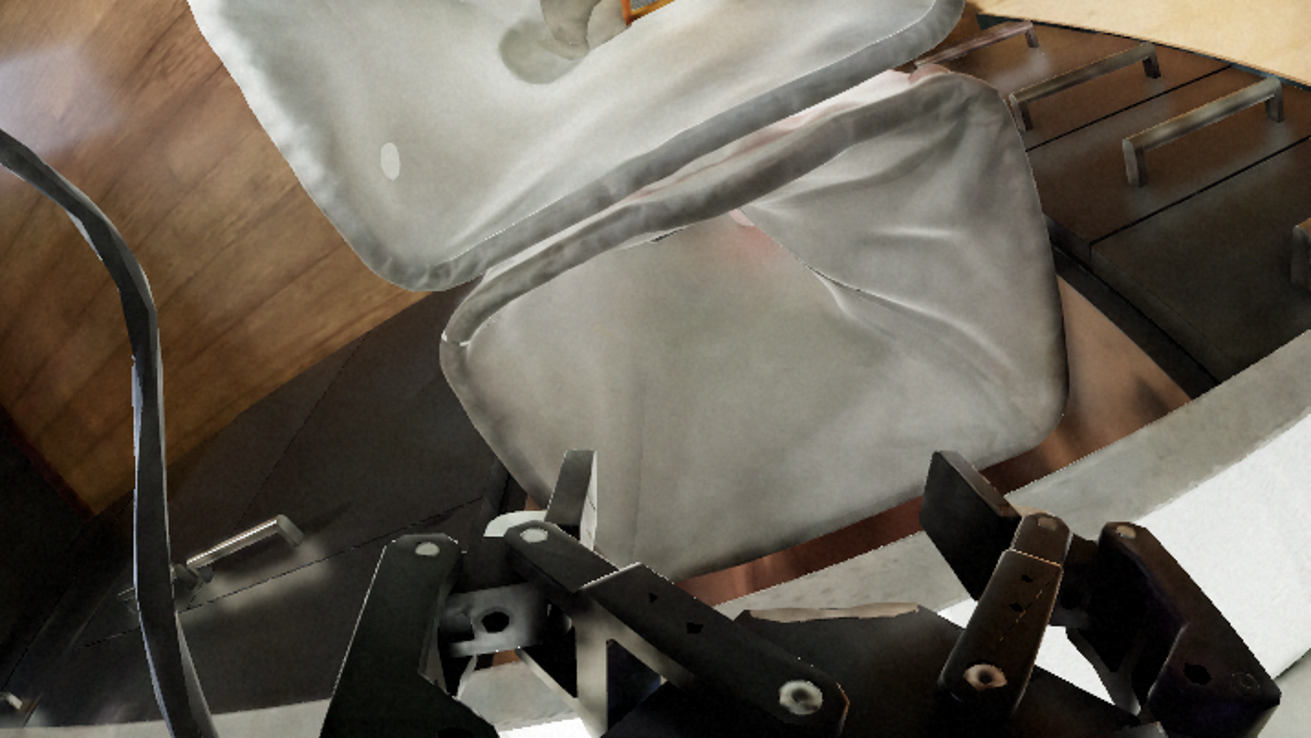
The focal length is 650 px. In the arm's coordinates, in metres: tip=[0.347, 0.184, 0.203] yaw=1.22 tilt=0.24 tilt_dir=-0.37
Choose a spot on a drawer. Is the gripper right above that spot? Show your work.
Drawer: pixel (1136, 162)
Going straight down, the gripper lands at: (702, 219)
Gap right in the picture ≈ 0.288 m
Gap up in the picture ≈ 0.061 m
Picture right, in the arm's axes = (cos(yaw), sin(yaw)) = (cos(1.22), sin(1.22)) = (0.344, 0.939)
Picture up, in the arm's axes = (-sin(yaw), cos(yaw)) = (-0.939, 0.344)
Move = gap right × picture right + gap up × picture up = 0.288 × (0.344, 0.939) + 0.061 × (-0.939, 0.344) = (0.042, 0.291) m
New position = tip + move = (0.347, 0.184) + (0.042, 0.291) = (0.389, 0.475) m
Distance to move = √(0.042² + 0.291²) = 0.294 m
Lined up (within 0.02 m)? 0.294 ≥ 0.02, so no
